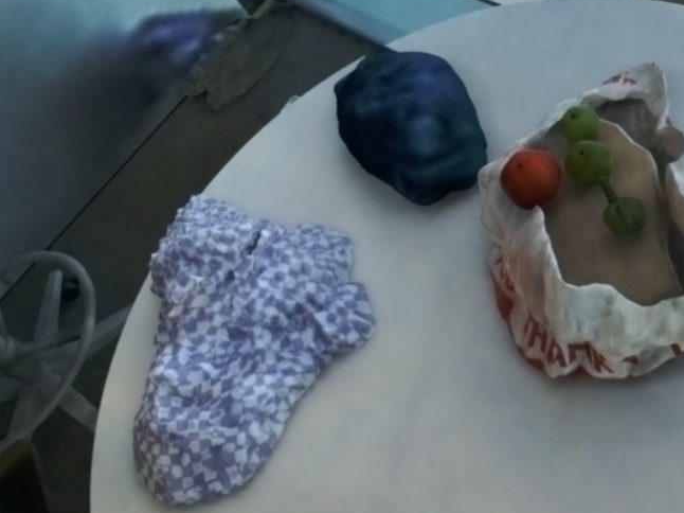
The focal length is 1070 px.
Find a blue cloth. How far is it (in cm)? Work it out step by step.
Location: (420, 157)
Edges: (364, 169), (462, 82)
Size in the image = √((462 - 364)² + (169 - 82)²) = 131 px
Real size ≈ 16.7 cm
Depth = focal length · real size / size in the image = 1070 · 16.7 / 131 = 136.4 cm
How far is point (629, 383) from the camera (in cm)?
106.8
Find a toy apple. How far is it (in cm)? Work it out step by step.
Location: (578, 159)
Edges: (564, 164), (612, 164)
Size in the image = 612 - 564 = 48 px
Real size ≈ 4.9 cm
Depth = focal length · real size / size in the image = 1070 · 4.9 / 48 = 109.2 cm
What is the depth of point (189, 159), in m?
2.82
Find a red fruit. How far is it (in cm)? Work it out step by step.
Location: (538, 179)
Edges: (500, 180), (561, 180)
Size in the image = 561 - 500 = 61 px
Real size ≈ 6.4 cm
Depth = focal length · real size / size in the image = 1070 · 6.4 / 61 = 112.3 cm
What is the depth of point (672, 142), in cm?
114.0
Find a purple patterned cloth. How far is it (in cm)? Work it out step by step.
Location: (216, 329)
Edges: (244, 484), (269, 220)
Size in the image = √((269 - 244)² + (484 - 220)²) = 265 px
Real size ≈ 34.3 cm
Depth = focal length · real size / size in the image = 1070 · 34.3 / 265 = 138.5 cm
